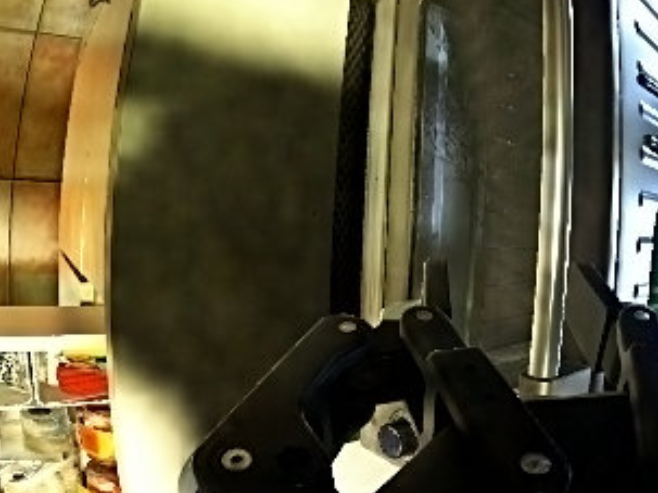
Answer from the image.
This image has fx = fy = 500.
1. how far away is the surface at (257,111) from the camera in this shot
39.5 cm
2. depth from camera for the surface at (111,329)
34.2 cm
3. Tell me if the surface at (27,85) is farther away than the surface at (235,424). Reply YES or NO.
YES
4. What's nearer the camera in this picture, the surface at (318,14) or the surface at (118,237)?
the surface at (118,237)
5. Guess how far the surface at (411,109) is from the lens.
37.6 cm
